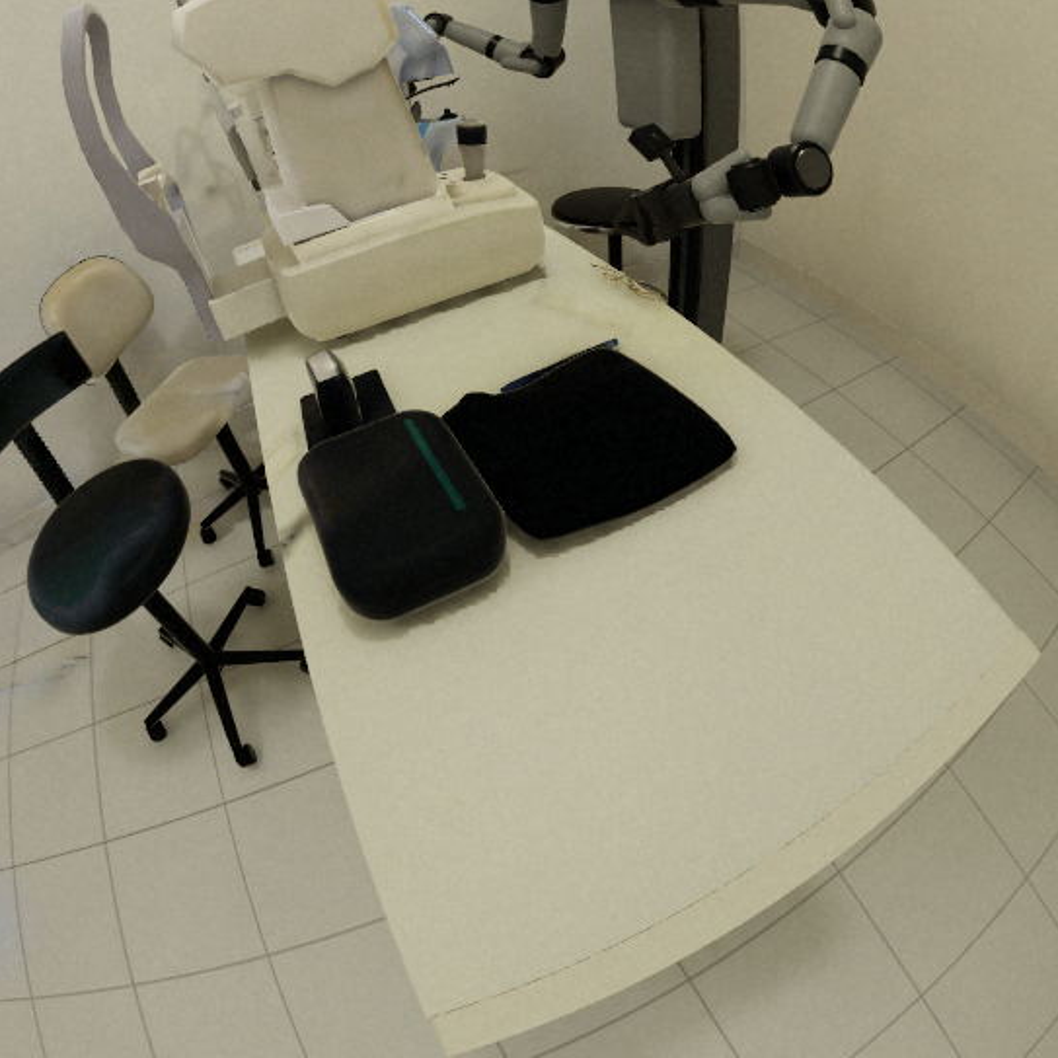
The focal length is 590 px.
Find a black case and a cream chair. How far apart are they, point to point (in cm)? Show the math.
Black case: pixel (400, 470), depth ≈ 44.9 cm
Cream chair: pixel (199, 415), depth ≈ 135.1 cm
Offset across the image ≈ 63.2 cm
Depth offset = 135.1 - 44.9 = 90.2 cm
Straight-line distance = √(offset across the image² + depth offset²) = √(63.2² + 90.2²) = 110.1 cm
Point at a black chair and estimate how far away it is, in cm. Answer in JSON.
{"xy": [113, 546], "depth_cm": 86.3}
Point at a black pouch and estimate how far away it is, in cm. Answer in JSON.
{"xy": [601, 439], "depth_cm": 48.1}
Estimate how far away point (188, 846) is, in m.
1.04
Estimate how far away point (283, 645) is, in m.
1.38
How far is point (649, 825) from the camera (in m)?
0.30
